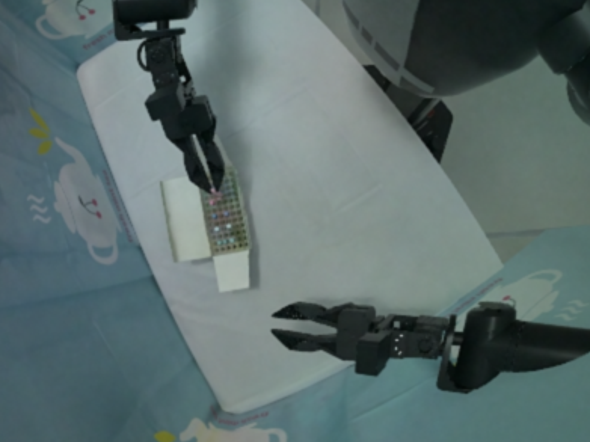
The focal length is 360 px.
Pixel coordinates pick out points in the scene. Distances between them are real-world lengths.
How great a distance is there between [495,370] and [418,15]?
0.453m

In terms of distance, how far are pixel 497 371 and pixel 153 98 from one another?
23.46 inches

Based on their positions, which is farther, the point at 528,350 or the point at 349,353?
the point at 349,353

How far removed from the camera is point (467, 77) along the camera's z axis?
1.174ft

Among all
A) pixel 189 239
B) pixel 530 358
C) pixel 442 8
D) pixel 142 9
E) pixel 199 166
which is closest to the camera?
pixel 442 8

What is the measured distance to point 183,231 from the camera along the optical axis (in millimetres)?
701

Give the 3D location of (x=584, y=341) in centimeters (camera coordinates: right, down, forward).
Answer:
(36.5, 16.3, 33.8)

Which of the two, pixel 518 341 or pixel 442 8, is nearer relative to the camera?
pixel 442 8

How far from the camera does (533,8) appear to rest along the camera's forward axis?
0.212 metres

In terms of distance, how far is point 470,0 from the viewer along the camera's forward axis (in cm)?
24.5

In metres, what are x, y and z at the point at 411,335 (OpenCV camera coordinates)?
(0.159, 0.157, 0.460)

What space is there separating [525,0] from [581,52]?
2.66 inches

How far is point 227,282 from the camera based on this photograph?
0.694 metres

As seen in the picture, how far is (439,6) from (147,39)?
0.408 metres

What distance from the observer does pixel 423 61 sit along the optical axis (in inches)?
14.81

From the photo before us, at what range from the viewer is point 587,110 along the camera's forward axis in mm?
260

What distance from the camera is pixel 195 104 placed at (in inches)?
20.52
